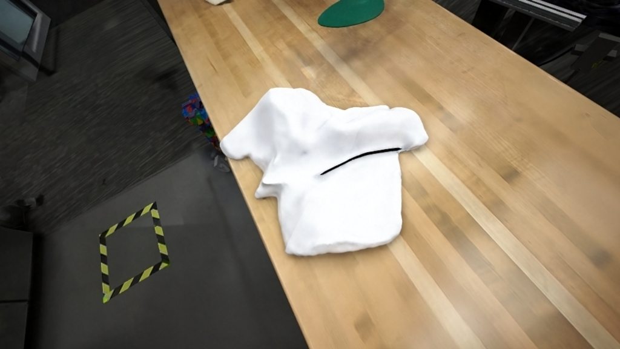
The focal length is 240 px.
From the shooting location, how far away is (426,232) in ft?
1.244

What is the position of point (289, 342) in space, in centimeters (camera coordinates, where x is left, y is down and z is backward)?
(10.3, 84.8, -123.4)

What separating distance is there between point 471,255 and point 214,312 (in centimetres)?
143.9

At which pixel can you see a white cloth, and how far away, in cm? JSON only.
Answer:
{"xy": [301, 160], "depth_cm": 42.7}

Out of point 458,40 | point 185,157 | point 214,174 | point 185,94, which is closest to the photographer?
point 458,40

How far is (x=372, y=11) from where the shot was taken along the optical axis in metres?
0.449

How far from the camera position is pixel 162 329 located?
1.393m

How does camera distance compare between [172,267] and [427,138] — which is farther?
[172,267]

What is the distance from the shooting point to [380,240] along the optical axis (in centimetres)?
36.4

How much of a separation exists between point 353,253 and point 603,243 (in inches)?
13.14

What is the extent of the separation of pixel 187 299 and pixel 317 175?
1.444m

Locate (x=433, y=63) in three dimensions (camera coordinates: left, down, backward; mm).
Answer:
(-255, -229, -505)

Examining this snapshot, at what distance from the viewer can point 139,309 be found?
1.471 m

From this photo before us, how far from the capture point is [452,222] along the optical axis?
0.377 metres

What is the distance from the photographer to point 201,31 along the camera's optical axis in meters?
0.724

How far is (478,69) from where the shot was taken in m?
0.477

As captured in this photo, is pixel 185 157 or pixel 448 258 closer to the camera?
pixel 448 258

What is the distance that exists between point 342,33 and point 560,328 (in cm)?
65.5
